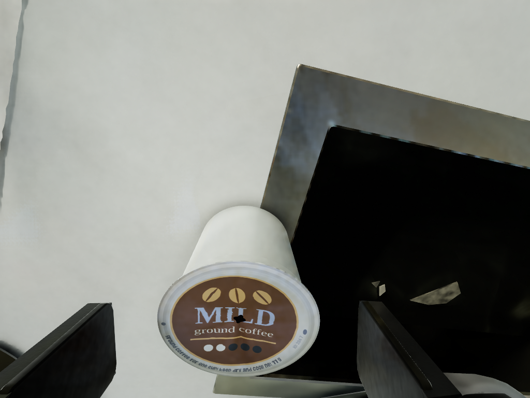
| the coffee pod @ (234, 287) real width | 4.7 centimeters |
